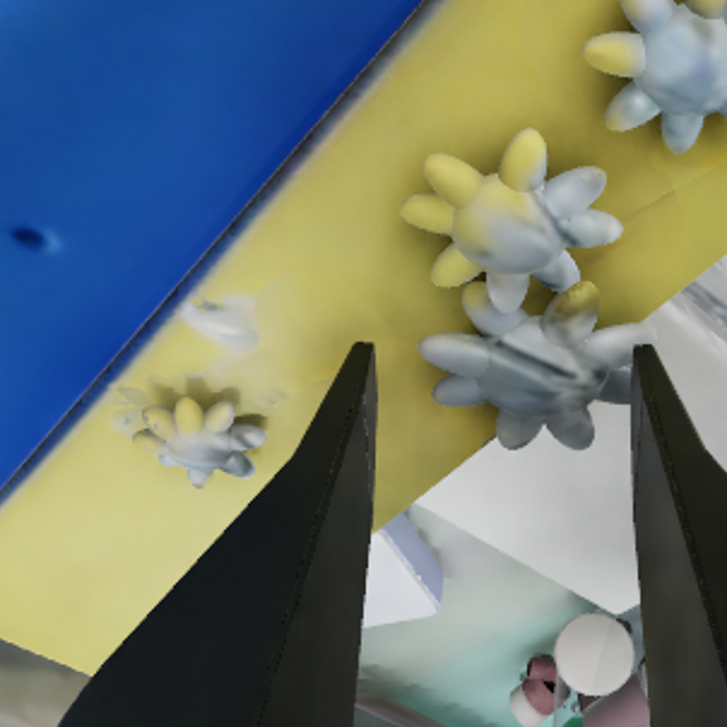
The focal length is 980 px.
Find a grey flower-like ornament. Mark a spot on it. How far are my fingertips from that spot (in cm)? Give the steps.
Where the fingertips would meet: pixel (506, 410), depth ~ 16.1 cm
Grey flower-like ornament: pixel (208, 444), depth ~ 17.3 cm
Forward = object depth - fingertip depth = 17.3 - 16.1 = 1.2 cm
Right of the fingertips ~ -5.3 cm
Down from the fingertips ~ 0.7 cm
Distance = sqrt(forward**2 + right**2 + down**2) = sqrt(1.2**2 + (-5.3)**2 + 0.7**2) = 5.5 cm
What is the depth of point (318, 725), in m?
0.122
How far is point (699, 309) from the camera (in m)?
0.240
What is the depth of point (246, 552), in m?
0.114
